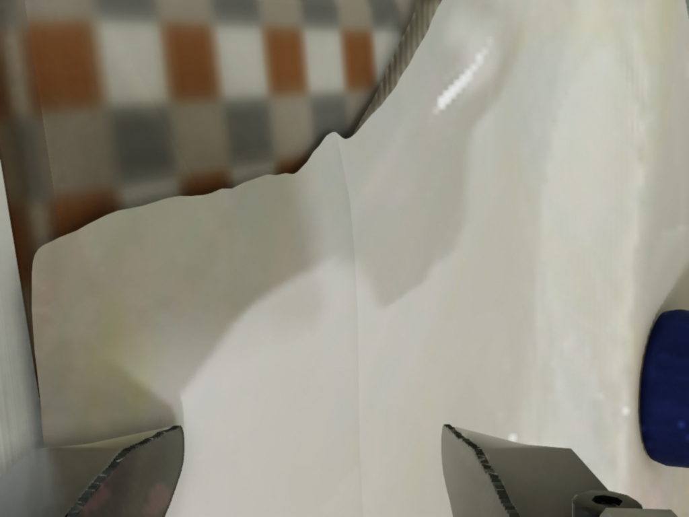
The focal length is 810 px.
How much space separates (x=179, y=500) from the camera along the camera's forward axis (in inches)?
5.78

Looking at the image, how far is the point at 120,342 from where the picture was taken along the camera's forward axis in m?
0.134

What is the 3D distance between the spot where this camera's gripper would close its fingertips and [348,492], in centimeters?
7.1

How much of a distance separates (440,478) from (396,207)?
0.088 meters

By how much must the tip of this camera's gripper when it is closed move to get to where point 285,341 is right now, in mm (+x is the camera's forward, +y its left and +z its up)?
(39, 8, 14)

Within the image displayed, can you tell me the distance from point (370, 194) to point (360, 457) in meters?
0.068

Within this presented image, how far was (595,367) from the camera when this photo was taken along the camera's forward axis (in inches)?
11.40

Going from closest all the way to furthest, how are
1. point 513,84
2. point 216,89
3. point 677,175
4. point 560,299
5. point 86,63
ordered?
point 86,63 < point 216,89 < point 513,84 < point 560,299 < point 677,175

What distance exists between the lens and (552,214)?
291 millimetres

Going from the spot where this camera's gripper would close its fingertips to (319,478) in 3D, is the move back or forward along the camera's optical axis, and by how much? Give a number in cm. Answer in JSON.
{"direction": "forward", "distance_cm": 5.2}

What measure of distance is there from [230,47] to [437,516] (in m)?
0.151

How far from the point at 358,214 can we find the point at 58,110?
0.083 m

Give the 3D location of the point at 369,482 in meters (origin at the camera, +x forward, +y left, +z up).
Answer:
(0.216, -0.007, -0.059)

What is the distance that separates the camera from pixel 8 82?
14.2 centimetres

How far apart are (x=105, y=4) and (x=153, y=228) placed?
0.042 metres

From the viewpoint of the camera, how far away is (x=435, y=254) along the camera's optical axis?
23.0 cm

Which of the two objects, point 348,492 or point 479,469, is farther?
point 348,492

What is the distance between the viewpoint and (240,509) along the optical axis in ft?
0.539

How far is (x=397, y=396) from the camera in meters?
0.225

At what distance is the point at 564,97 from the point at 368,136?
11.7 centimetres

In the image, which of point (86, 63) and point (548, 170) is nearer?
point (86, 63)

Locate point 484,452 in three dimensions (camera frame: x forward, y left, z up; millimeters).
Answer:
(105, -18, -25)

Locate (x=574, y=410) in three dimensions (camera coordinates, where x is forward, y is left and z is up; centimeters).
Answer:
(29.3, -8.3, -5.5)

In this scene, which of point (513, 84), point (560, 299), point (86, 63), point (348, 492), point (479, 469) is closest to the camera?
point (479, 469)

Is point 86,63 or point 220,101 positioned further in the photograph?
point 220,101

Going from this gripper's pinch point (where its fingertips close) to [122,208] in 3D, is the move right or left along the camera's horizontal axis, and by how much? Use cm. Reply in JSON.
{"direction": "left", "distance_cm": 3.6}

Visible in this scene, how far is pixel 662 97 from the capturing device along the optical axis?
30.7 centimetres
